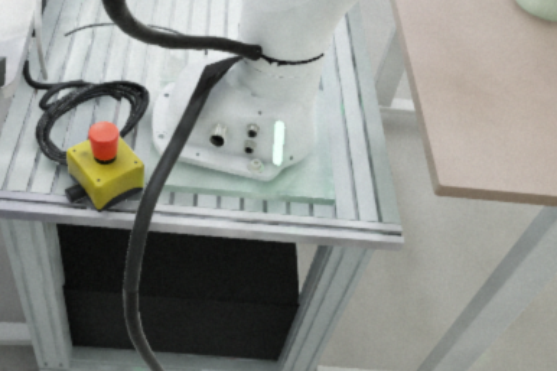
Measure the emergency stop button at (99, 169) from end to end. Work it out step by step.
Actual size ≈ 9.5 cm
Endpoints: (66, 194), (129, 148)
Size in pixels = √((129 − 66)² + (194 − 148)²) = 78 px
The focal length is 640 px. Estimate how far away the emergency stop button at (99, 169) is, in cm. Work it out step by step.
Depth = focal length × actual size / size in pixels = 640 × 9.5 / 78 = 77.9 cm
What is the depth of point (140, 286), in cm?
113.5
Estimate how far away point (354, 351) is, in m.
1.522
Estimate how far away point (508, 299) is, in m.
1.084
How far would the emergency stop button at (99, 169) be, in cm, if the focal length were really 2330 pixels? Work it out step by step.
Depth = focal length × actual size / size in pixels = 2330 × 9.5 / 78 = 283.8 cm
